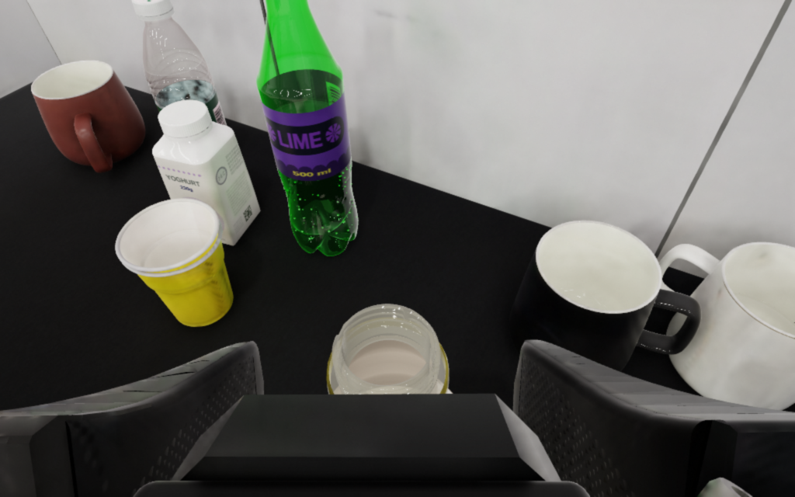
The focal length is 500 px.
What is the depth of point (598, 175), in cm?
43.0
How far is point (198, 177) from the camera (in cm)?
42.0
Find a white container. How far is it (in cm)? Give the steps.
Location: (189, 163)
Opposite edges: (176, 101), (234, 245)
Size in pixels = sqrt((234 - 176)^2 + (245 - 101)^2) = 155 px
Physical size: about 13.5 cm
Distance from the camera = focal length * physical size / size in pixels = 500 * 13.5 / 155 = 43.5 cm
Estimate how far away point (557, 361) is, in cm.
9.6
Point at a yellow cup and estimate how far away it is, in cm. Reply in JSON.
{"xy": [184, 290], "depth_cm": 37.3}
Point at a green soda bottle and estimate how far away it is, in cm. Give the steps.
Location: (318, 200)
Opposite edges: (267, 131), (347, 123)
Size in pixels = sqrt((347 - 267)^2 + (131 - 123)^2) = 80 px
Physical size: about 5.9 cm
Distance from the camera = focal length * physical size / size in pixels = 500 * 5.9 / 80 = 36.9 cm
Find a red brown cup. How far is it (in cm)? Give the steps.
Location: (78, 112)
Opposite edges: (59, 65), (117, 161)
Size in pixels = sqrt((117 - 59)^2 + (161 - 65)^2) = 112 px
Physical size: about 11.7 cm
Distance from the camera = focal length * physical size / size in pixels = 500 * 11.7 / 112 = 52.2 cm
